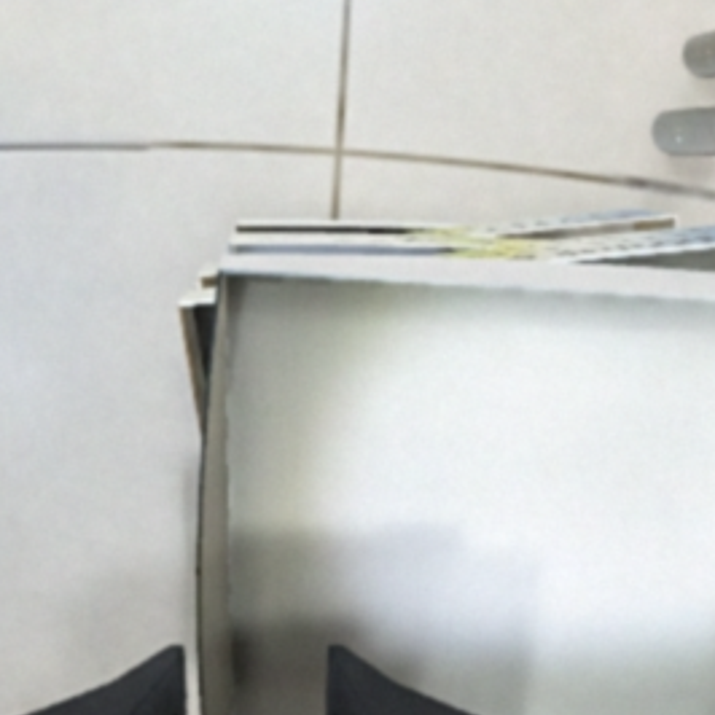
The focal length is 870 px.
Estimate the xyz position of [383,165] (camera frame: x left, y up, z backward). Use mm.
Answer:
(-10, 69, -308)

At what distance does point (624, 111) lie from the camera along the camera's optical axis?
1.027ft

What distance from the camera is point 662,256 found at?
220mm

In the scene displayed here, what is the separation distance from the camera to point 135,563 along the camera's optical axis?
0.330 metres

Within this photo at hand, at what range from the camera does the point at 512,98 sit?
1.010ft

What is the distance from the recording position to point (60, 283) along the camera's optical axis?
0.304 meters

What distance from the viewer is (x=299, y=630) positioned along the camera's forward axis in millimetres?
195

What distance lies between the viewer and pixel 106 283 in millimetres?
306

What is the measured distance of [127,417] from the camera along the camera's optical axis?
317mm

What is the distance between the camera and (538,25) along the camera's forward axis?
0.994ft
